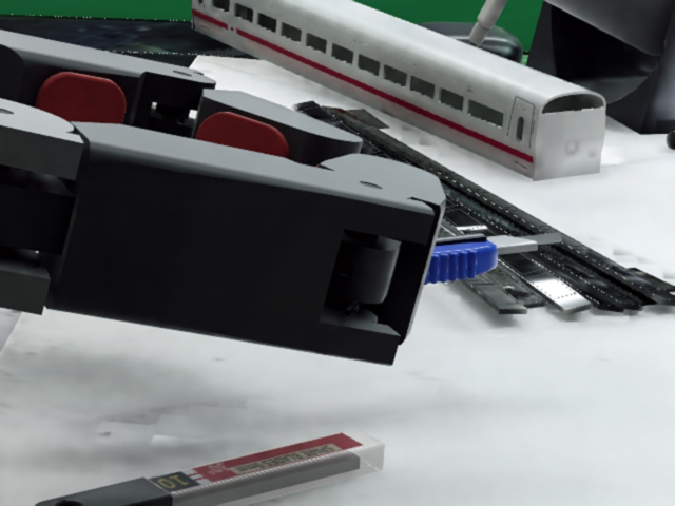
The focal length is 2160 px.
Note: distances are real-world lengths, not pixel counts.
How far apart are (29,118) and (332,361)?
196 millimetres

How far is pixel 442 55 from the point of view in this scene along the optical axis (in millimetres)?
927

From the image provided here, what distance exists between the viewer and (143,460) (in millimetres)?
590

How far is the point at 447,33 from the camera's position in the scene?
1.09m

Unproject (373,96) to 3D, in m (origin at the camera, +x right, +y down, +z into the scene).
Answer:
(0.016, -0.070, 0.969)

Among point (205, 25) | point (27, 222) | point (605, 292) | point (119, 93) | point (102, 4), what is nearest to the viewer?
point (27, 222)

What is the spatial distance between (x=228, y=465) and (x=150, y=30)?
23.35 inches

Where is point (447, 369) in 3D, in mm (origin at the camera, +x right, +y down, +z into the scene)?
(34, 36, 667)

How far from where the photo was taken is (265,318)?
0.52 metres

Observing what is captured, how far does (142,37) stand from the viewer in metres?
1.11

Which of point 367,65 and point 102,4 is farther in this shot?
point 102,4

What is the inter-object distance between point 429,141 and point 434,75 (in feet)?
0.09

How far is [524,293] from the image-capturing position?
72.6cm

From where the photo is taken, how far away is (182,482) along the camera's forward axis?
55.7 cm

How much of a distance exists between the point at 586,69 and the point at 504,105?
0.17m

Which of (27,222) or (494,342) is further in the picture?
(494,342)

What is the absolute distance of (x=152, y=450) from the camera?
59.7 cm
